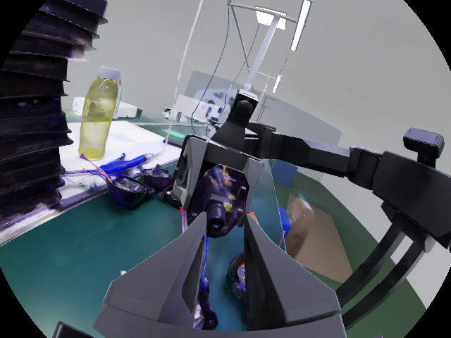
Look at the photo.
Lateral offset, tool tip to the point at [234, 189]? (Unit: cm)
Answer:
right: 0.5
What does the arm have to do, in the gripper's frame, to bring its fingertips to the black tray located at [60, 72]? (Unit: cm)
Answer:
left: 20.8, up: 13.5 and forward: 6.8
pointing at the point at [268, 228]: required horizontal and vertical move
(Unit: cm)
Answer:
right: 10.4 and down: 25.1
Relative to the claw's center line in the wrist camera, how far up or down is the point at [234, 189]? (Unit: cm)
Answer:
up: 0.9
